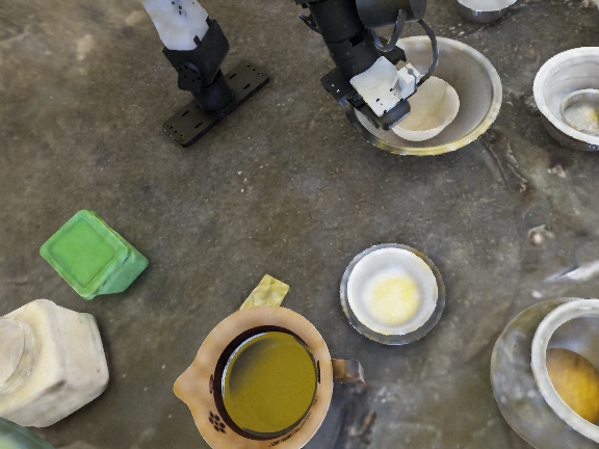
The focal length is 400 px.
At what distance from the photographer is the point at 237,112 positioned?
0.71 meters

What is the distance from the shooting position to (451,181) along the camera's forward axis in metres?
0.57

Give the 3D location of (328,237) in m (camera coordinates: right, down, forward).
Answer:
(0.043, 0.019, 0.576)

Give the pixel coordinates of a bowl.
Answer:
(399, 296)

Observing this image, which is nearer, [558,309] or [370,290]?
[558,309]

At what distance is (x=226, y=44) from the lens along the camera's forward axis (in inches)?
24.38

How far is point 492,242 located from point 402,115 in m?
0.21

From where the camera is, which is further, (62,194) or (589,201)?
(62,194)

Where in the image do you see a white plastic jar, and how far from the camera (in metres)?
(3, 361), 0.543 metres

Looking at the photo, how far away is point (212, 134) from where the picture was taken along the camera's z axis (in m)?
0.70

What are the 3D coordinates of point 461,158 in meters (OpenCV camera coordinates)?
(0.245, -0.100, 0.587)

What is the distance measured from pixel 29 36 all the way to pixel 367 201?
842mm

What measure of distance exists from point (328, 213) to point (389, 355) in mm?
218

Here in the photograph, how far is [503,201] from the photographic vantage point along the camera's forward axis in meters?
0.55

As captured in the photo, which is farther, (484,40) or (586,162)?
(484,40)

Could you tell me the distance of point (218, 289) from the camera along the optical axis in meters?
0.58

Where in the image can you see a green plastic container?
(93,259)

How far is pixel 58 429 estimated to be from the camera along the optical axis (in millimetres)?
539

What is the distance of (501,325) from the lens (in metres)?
0.48

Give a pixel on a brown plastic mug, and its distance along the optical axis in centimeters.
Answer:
(249, 393), 43.4 centimeters

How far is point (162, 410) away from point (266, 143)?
41.4 centimetres
